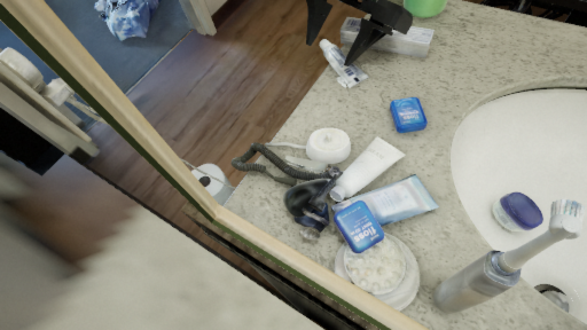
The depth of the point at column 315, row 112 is 505 millimetres.
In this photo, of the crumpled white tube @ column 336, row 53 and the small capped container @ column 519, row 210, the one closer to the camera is the small capped container.
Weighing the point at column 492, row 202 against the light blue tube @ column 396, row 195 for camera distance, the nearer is the light blue tube @ column 396, row 195.
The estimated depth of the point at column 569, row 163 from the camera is 526 millimetres.
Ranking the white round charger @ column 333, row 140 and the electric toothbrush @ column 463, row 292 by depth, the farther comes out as the white round charger.
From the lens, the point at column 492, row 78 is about 490 millimetres away.
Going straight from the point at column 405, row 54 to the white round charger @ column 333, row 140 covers 214 millimetres.
